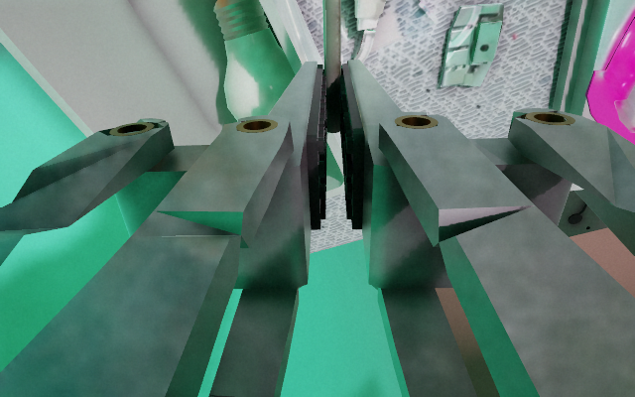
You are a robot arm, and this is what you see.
Along the viewing axis, the surface at column 261, row 37 lies beyond the surface at column 348, row 99 by 11.0 cm.
Between the white cord at column 366, row 41 and the surface at column 202, row 7, the distance is 9.8 cm.
In this image, the depth of the white cord at column 366, row 41 is roughly 21.3 cm.
Along the camera's viewing axis, the surface at column 583, row 29 is 20.5 cm out.
